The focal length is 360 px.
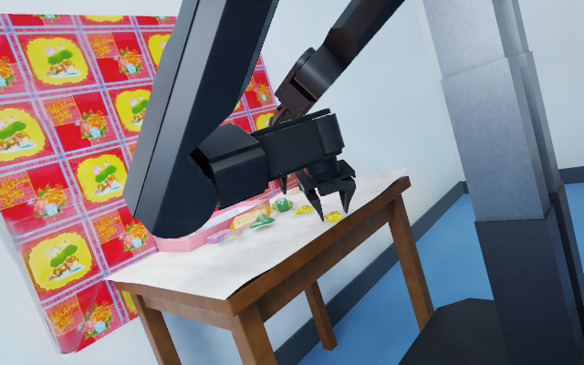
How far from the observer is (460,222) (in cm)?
206.3

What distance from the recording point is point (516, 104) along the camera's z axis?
0.405m

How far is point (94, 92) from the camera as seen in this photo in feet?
2.999

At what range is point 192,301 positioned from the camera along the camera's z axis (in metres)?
0.598

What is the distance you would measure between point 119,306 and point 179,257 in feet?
0.715

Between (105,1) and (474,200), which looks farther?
(105,1)

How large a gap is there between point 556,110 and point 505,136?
2.094m

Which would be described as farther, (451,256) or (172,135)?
(451,256)

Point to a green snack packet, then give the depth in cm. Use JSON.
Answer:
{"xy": [258, 224], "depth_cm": 84.0}

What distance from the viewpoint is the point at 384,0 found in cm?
70.4

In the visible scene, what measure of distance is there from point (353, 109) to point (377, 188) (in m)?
0.927

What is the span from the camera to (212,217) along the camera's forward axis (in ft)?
3.623

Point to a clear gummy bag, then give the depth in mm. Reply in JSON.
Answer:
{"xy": [231, 237], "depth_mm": 815}

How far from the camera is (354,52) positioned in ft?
2.713

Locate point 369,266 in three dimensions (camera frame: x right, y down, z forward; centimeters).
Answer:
(35.0, 38.3, 163.7)

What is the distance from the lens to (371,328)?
1.340 m

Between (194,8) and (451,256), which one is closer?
(194,8)

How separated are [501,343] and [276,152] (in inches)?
24.32

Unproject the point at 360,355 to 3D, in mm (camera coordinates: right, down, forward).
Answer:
(231, 581, 1210)
